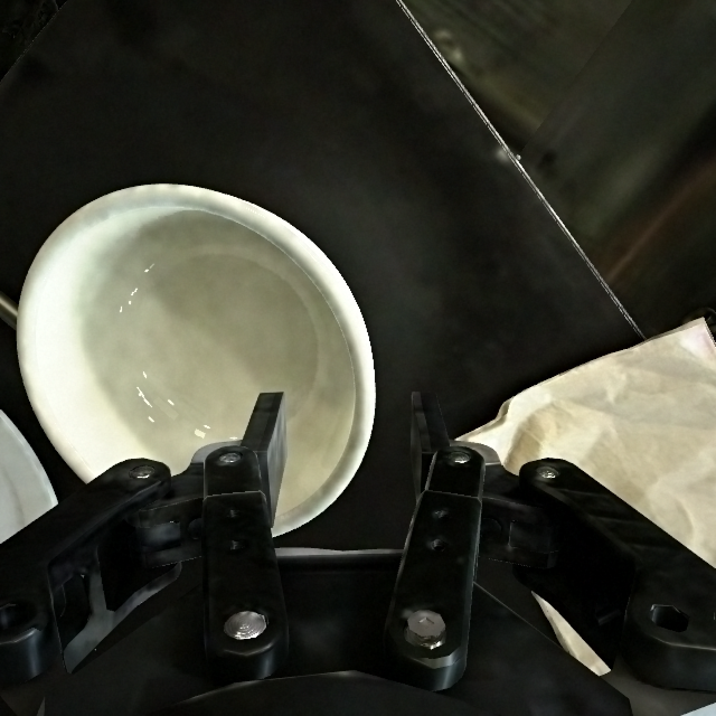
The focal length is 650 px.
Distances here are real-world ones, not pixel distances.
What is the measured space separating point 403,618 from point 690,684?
0.04 m

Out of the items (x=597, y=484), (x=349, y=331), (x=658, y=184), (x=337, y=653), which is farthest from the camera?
(x=658, y=184)

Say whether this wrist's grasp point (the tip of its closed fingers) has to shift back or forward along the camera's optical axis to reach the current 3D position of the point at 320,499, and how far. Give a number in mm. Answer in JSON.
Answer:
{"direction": "forward", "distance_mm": 34}

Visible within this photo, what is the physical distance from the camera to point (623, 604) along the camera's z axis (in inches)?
5.02

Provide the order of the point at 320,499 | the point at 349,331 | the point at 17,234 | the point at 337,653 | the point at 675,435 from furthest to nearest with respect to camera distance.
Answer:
the point at 17,234, the point at 675,435, the point at 320,499, the point at 349,331, the point at 337,653

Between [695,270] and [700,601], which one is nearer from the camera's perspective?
[700,601]

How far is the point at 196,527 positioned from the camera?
0.15 metres

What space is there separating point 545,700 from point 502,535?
55mm

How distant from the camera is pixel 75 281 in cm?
23.8

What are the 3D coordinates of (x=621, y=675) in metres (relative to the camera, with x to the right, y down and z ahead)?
(0.041, 0.049, 0.100)

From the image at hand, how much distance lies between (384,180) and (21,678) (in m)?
0.20

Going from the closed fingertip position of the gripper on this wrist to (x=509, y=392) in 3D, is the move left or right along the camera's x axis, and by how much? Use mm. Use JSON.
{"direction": "right", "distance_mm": 65}

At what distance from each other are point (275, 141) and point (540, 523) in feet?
0.59

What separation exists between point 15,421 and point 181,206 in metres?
0.19

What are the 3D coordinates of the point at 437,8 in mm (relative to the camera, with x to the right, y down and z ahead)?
(106, -462, 861)

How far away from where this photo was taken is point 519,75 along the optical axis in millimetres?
868

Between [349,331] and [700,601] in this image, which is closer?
[700,601]

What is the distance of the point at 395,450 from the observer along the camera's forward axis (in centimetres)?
28.7

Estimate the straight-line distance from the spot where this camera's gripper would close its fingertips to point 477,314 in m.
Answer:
0.09

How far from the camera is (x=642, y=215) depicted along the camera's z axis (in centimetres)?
89.4

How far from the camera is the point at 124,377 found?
0.27 m

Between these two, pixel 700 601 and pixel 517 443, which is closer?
pixel 700 601

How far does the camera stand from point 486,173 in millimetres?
240

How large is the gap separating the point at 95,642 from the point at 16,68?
0.24 m

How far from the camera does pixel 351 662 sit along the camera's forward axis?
94 millimetres

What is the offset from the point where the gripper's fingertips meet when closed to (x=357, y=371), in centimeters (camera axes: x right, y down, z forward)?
(0.3, -1.4, 1.4)

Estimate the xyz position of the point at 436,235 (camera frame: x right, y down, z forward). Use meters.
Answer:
(0.030, -0.047, 0.251)
